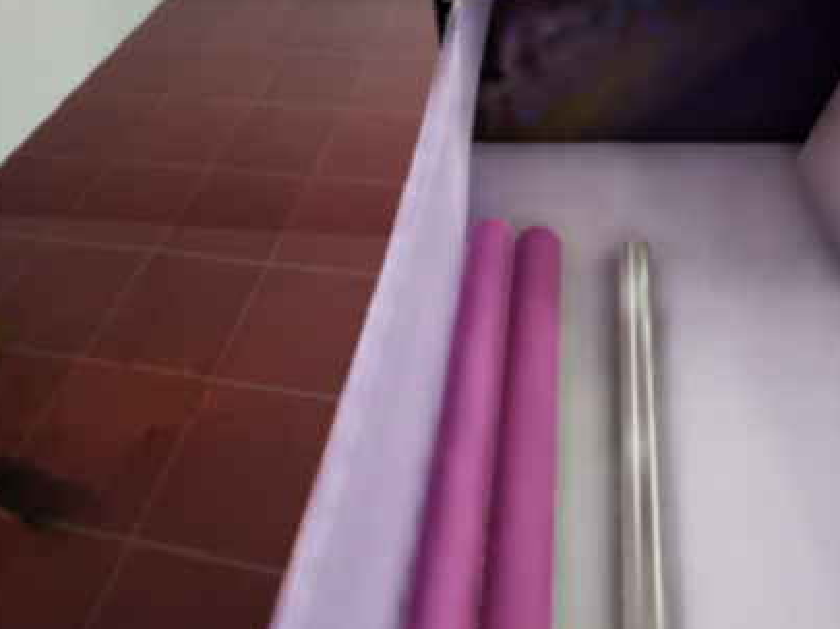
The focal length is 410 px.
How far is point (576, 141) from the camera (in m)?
0.15
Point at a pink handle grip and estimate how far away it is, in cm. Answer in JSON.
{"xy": [522, 561], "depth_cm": 7.5}
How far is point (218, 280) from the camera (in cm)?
117.5
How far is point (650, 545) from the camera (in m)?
0.08
